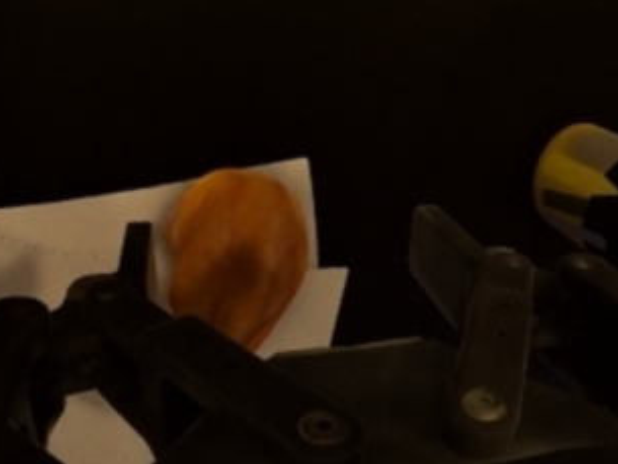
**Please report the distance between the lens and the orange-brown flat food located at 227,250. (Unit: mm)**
232

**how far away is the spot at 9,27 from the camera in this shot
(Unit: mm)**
191

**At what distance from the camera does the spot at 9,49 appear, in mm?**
195

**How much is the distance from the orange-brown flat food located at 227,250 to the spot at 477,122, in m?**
0.131

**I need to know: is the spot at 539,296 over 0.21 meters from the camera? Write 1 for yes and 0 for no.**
0

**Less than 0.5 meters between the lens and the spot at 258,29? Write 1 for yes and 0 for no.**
1

